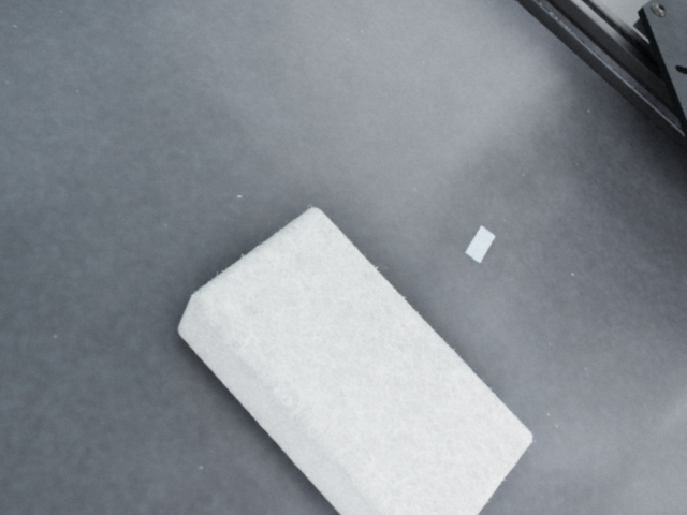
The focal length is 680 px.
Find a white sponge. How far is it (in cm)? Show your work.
Location: (404, 423)
Edge pixels: (287, 455), (430, 326)
Size in pixels = √((430 − 287)² + (455 − 326)²) = 193 px
Real size ≈ 6.2 cm
Distance from the camera = focal length × real size ÷ size in pixels = 680 × 6.2 ÷ 193 = 21.8 cm
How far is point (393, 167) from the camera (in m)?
0.29
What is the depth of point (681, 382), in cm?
29.1
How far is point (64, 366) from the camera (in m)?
0.21
